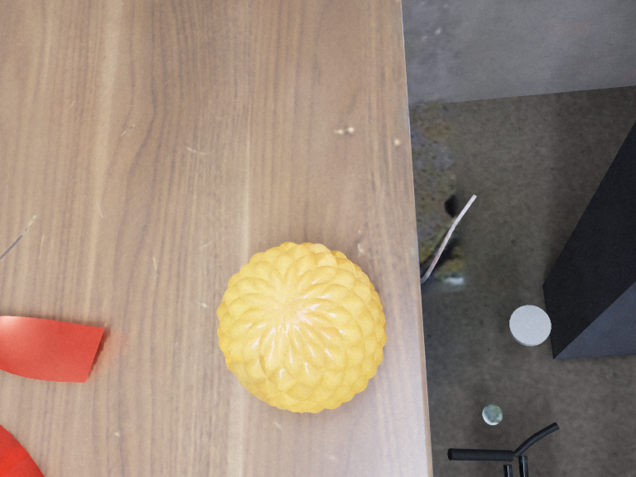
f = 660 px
Q: Looking at the yellow bumpy ornament located at (301, 295), how wide is it?
(A) 44 millimeters
(B) 12 millimeters
(C) 84 millimeters
(D) 23 millimeters
A: C
Q: Is it the red ribbon located at (73, 344) or the yellow bumpy ornament located at (301, 295) that's farther from the camera?
(A) the yellow bumpy ornament
(B) the red ribbon
A: B
